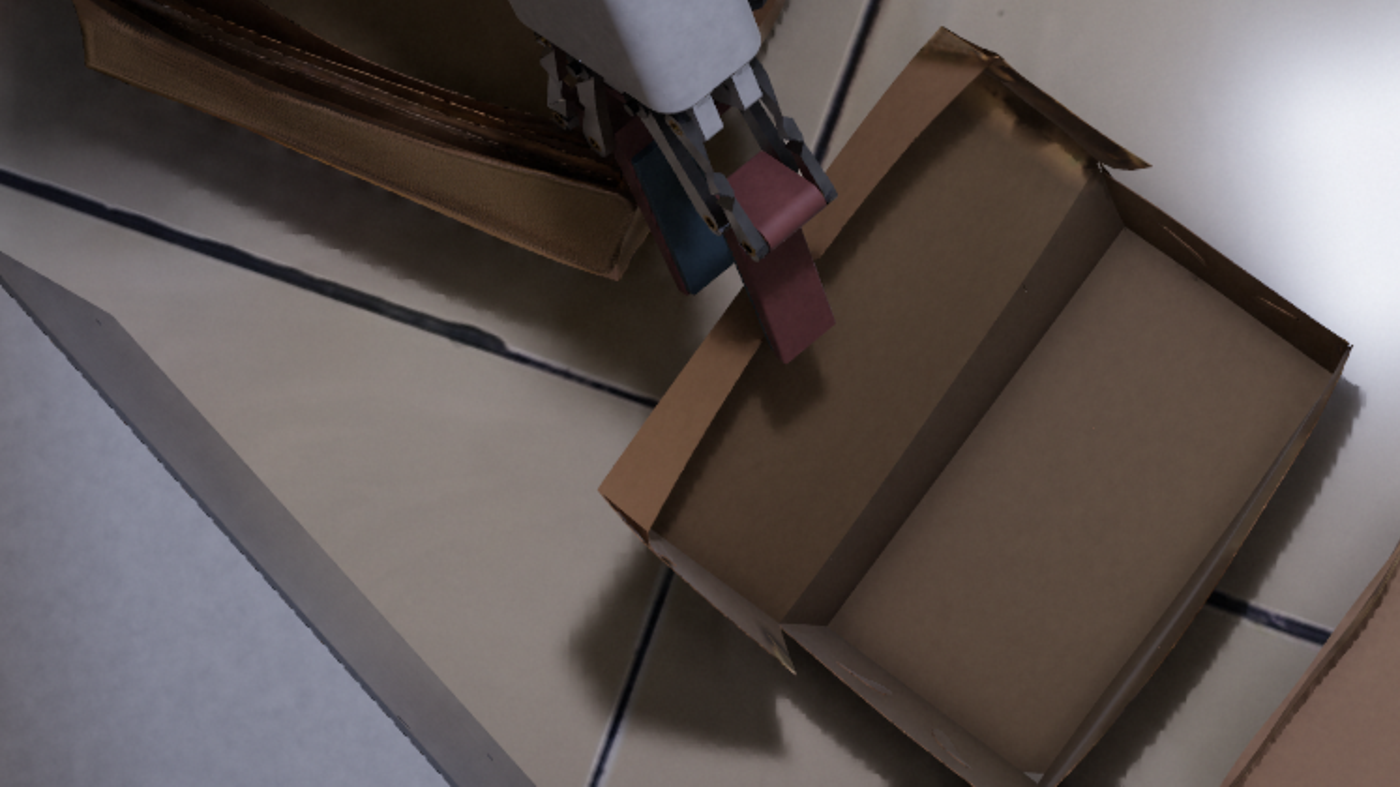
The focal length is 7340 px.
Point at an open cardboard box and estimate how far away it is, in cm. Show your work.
Pixel: (1063, 443)
Opposite edges: (818, 659), (1148, 202)
Span in pixels = √((1148 − 818)² + (659 − 202)²) = 564 px
True span ≈ 17.9 cm
Distance from the camera = focal length × true span ÷ span in pixels = 7340 × 17.9 ÷ 564 = 233.0 cm
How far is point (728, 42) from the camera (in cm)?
211.7
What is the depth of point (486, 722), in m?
2.354
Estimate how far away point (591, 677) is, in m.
2.352
